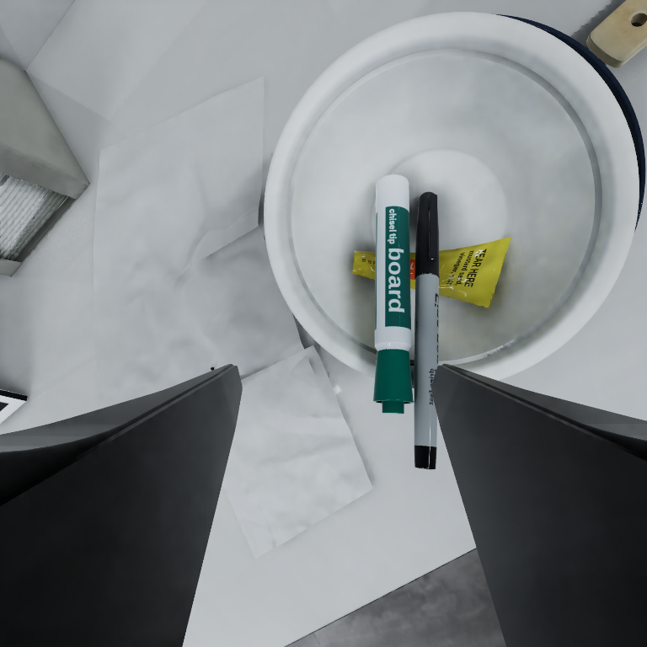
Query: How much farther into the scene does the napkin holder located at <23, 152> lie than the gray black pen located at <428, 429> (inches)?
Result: About 6.1 in.
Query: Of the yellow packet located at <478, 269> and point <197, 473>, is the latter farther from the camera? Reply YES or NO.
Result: NO.
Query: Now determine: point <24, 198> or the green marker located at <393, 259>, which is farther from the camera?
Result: Point <24, 198>.
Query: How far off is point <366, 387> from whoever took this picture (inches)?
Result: About 10.9 in.
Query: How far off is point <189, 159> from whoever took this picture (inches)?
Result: About 13.2 in.
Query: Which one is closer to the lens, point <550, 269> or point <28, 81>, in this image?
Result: Point <550, 269>.
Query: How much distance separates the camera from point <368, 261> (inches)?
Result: About 9.0 in.
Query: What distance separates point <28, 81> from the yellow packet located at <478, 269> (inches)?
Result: About 19.1 in.
